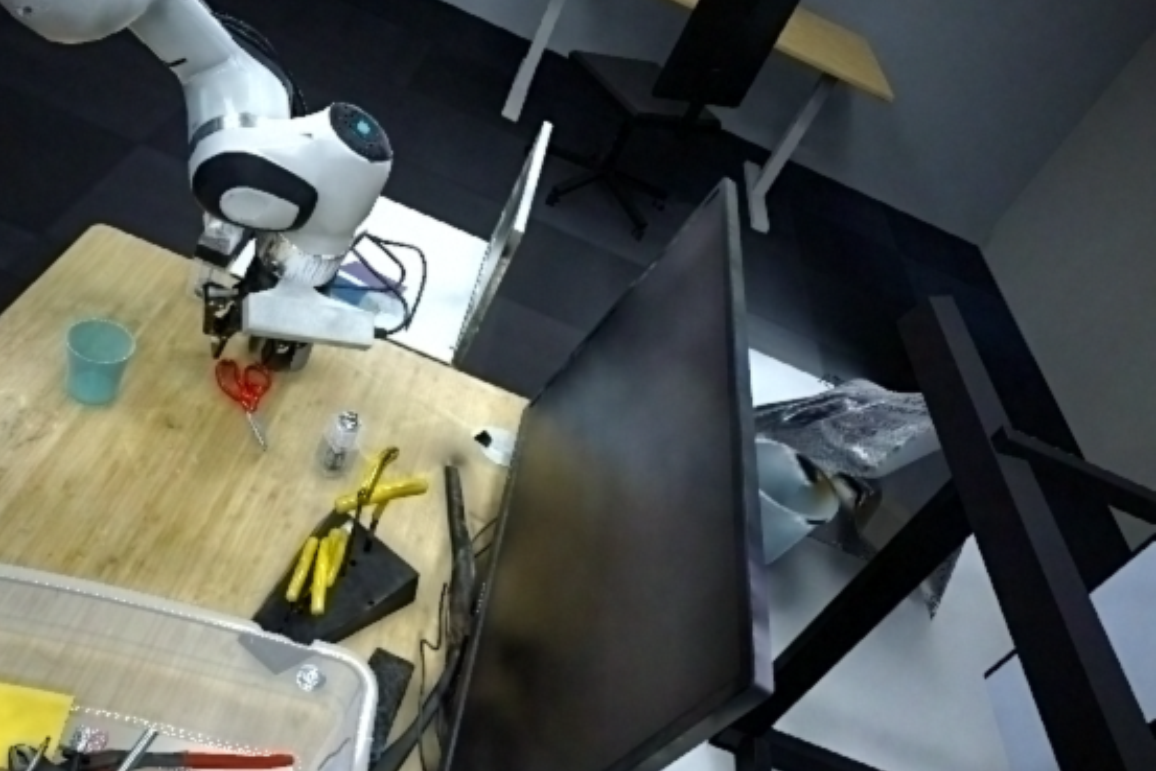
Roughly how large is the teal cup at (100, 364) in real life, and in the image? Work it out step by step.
Actual span ≈ 10.2 cm
Endpoints: (100, 319), (100, 405)
Apparent span = 405 - 319 = 86 px
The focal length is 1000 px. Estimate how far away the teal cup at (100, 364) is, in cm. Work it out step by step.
Depth = focal length · actual span / apparent span = 1000 · 10.2 / 86 = 118.6 cm
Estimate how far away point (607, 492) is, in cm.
94.2
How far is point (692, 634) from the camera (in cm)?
66.4
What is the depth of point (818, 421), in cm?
139.0
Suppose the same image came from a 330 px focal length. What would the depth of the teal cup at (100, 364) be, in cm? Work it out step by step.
Depth = focal length · actual span / apparent span = 330 · 10.2 / 86 = 39.1 cm
